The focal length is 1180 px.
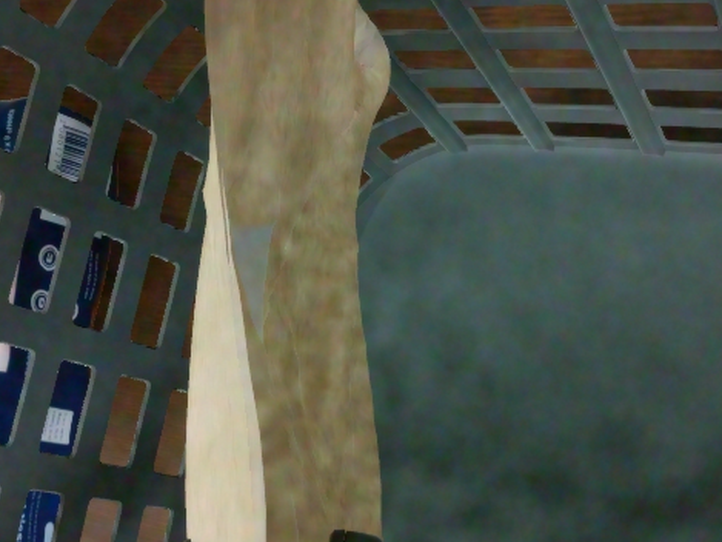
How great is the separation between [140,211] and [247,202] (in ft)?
0.775

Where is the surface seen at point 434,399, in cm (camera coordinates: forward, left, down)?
(39.7, -2.5, 4.3)

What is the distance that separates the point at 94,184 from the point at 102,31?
0.246 meters

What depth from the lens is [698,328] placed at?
36.5 centimetres

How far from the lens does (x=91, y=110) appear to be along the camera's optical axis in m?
0.533

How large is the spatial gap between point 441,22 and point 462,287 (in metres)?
0.120

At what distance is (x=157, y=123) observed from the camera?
0.332m

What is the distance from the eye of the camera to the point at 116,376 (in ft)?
1.081

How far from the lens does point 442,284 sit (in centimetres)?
40.6

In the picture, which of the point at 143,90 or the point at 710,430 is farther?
the point at 710,430

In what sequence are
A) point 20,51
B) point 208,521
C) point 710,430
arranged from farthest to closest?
1. point 710,430
2. point 20,51
3. point 208,521

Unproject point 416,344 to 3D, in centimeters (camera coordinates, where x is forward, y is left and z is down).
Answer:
(40.5, -1.9, 2.5)

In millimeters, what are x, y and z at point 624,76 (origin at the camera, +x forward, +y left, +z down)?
(325, -72, -53)

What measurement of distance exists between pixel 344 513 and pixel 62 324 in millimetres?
168

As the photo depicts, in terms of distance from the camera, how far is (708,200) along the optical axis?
0.373 metres

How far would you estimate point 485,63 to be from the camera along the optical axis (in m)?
0.337

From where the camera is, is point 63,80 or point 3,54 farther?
point 3,54

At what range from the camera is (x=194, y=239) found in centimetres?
35.2

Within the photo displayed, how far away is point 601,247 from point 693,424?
0.064 metres

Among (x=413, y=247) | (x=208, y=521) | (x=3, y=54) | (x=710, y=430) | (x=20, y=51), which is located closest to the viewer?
(x=208, y=521)

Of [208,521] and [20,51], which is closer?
[208,521]

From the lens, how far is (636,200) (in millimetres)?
384

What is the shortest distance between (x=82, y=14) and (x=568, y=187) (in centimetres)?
17.2
